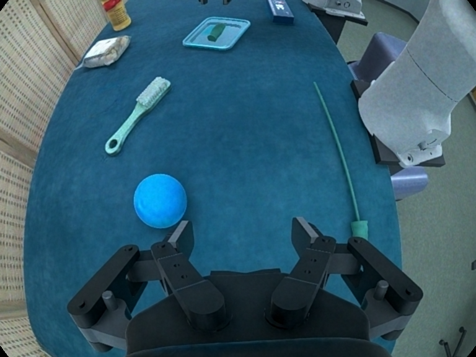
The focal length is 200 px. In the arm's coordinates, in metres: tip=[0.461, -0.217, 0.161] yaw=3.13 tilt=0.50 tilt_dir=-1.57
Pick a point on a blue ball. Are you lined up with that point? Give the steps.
Blue ball: at (154, 207)
Going straight down, the gripper lands at: (242, 235)
Error right in the image ≈ -0.089 m
Error up in the image ≈ 0.025 m
Image right, in the arm's axes = (cos(yaw), sin(yaw)) = (cos(3.13), sin(3.13)) = (-1.000, 0.012)
Image up, in the arm's axes = (-sin(yaw), cos(yaw)) = (-0.012, -1.000)
Move = error right · image right + error up · image up = -0.089 · (-1.000, 0.012) + 0.025 · (-0.012, -1.000) = (0.089, -0.026) m
Target = tip + move = (0.461, -0.217) + (0.089, -0.026) = (0.550, -0.243) m
Length of the move = √(0.089² + (-0.026)²) = 0.093 m
Lined up (within 0.02 m)? 0.093 ≥ 0.02, so no
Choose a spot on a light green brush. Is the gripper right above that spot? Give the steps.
Light green brush: at (150, 102)
Going straight down, the gripper lands at: (242, 235)
Error right in the image ≈ -0.144 m
Error up in the image ≈ 0.207 m
Image right, in the arm's axes = (cos(yaw), sin(yaw)) = (cos(3.13), sin(3.13)) = (-1.000, 0.012)
Image up, in the arm's axes = (-sin(yaw), cos(yaw)) = (-0.012, -1.000)
Move = error right · image right + error up · image up = -0.144 · (-1.000, 0.012) + 0.207 · (-0.012, -1.000) = (0.142, -0.209) m
Target = tip + move = (0.461, -0.217) + (0.142, -0.209) = (0.603, -0.426) m
Length of the move = √(0.142² + (-0.209)²) = 0.253 m
Lined up (within 0.02 m)? 0.253 ≥ 0.02, so no
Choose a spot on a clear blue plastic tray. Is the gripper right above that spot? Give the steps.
Clear blue plastic tray: at (199, 33)
Going straight down, the gripper lands at: (242, 235)
Error right in the image ≈ -0.082 m
Error up in the image ≈ 0.430 m
Image right, in the arm's axes = (cos(yaw), sin(yaw)) = (cos(3.13), sin(3.13)) = (-1.000, 0.012)
Image up, in the arm's axes = (-sin(yaw), cos(yaw)) = (-0.012, -1.000)
Move = error right · image right + error up · image up = -0.082 · (-1.000, 0.012) + 0.430 · (-0.012, -1.000) = (0.077, -0.431) m
Target = tip + move = (0.461, -0.217) + (0.077, -0.431) = (0.538, -0.648) m
Length of the move = √(0.077² + (-0.431)²) = 0.438 m
Lined up (within 0.02 m)? 0.438 ≥ 0.02, so no
